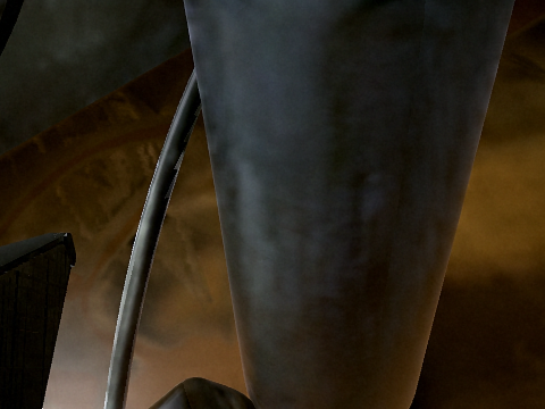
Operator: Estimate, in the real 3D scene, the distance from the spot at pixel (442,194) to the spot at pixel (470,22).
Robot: About 4.4 cm
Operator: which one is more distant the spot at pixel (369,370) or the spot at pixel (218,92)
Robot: The spot at pixel (369,370)
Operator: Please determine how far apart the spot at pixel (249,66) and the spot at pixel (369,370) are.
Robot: About 10.7 cm
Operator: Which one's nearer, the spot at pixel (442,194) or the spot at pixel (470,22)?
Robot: The spot at pixel (470,22)
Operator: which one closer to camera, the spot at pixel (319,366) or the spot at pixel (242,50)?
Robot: The spot at pixel (242,50)
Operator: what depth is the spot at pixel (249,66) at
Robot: About 12.2 cm
